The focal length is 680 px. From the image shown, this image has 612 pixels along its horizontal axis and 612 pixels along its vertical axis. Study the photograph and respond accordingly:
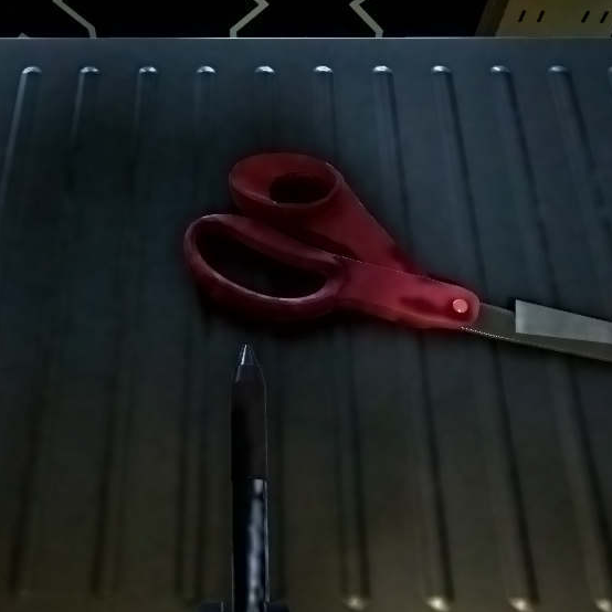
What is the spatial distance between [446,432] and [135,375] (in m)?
0.120

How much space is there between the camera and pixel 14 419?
246 mm

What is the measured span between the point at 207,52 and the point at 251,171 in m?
0.091

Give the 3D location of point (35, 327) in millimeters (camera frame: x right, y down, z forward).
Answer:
(-109, 9, 265)

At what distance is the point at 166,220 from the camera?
295mm

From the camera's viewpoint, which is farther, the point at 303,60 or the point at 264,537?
the point at 303,60

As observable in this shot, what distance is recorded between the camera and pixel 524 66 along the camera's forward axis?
0.354 m

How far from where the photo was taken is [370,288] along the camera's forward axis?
271mm

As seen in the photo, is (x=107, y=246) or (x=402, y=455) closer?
(x=402, y=455)

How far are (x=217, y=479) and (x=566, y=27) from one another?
39.7cm

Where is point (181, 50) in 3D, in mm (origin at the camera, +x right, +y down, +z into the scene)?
(-63, -127, 343)

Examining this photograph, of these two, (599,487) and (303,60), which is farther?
(303,60)

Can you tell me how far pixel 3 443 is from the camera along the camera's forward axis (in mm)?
242

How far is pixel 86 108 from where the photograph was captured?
0.319 meters

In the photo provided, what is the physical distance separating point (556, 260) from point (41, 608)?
242 mm

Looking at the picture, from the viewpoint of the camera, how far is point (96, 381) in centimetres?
25.7

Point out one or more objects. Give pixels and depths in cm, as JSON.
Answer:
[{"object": "red scissors", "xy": [394, 281], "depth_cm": 27.4}]

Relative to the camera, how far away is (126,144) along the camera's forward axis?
0.312 metres
